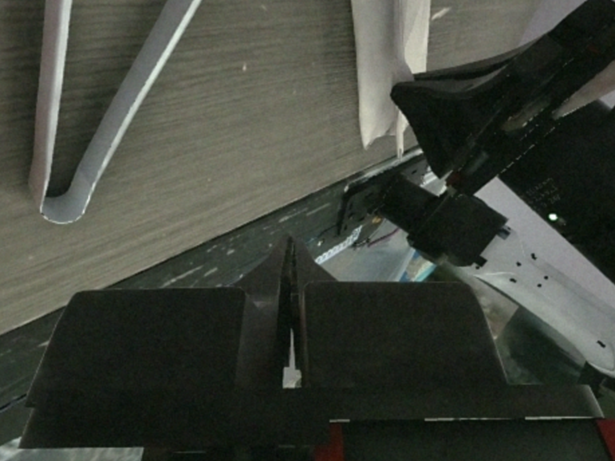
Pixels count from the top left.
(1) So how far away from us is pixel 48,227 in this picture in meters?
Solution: 0.169 meters.
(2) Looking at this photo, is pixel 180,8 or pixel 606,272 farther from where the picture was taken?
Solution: Pixel 606,272.
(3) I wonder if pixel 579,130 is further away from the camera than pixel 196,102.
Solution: Nope.
